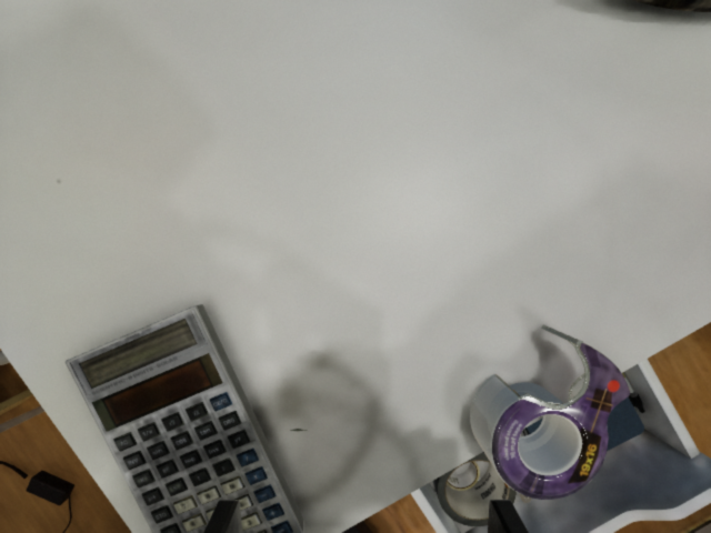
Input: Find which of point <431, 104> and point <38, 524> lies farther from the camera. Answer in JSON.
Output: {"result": "point <38, 524>"}
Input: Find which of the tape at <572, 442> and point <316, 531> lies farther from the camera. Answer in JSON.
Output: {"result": "point <316, 531>"}
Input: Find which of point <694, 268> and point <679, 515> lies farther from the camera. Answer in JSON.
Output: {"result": "point <679, 515>"}
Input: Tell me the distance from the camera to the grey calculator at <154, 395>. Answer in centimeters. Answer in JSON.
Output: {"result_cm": 15.2}
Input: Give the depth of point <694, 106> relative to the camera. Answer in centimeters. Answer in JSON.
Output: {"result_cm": 15.2}
